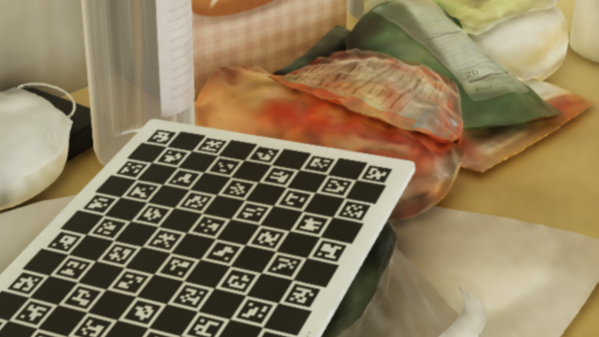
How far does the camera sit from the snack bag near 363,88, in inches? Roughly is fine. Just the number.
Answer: 31
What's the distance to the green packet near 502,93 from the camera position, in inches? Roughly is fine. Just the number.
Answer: 34
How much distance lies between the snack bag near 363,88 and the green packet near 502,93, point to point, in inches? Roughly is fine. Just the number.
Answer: 6
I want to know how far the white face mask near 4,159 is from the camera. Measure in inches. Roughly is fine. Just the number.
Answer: 29
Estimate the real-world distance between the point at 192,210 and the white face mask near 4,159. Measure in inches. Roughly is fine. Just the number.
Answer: 6
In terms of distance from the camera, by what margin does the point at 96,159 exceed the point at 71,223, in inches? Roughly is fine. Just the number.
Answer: 6
